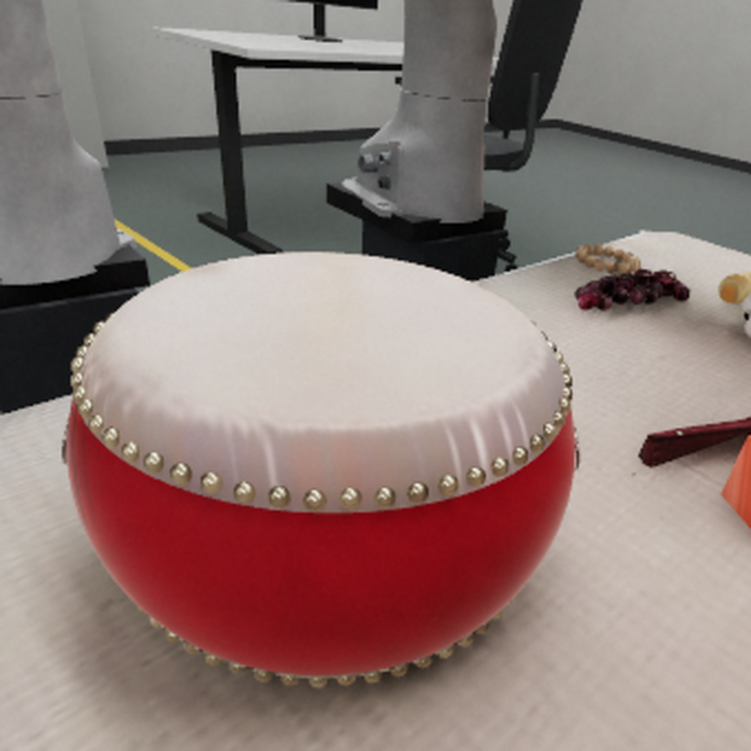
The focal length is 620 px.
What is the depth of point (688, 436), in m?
0.44
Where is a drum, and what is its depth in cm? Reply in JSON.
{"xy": [365, 522], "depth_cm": 20.8}
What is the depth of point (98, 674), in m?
0.27
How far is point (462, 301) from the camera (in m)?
0.31
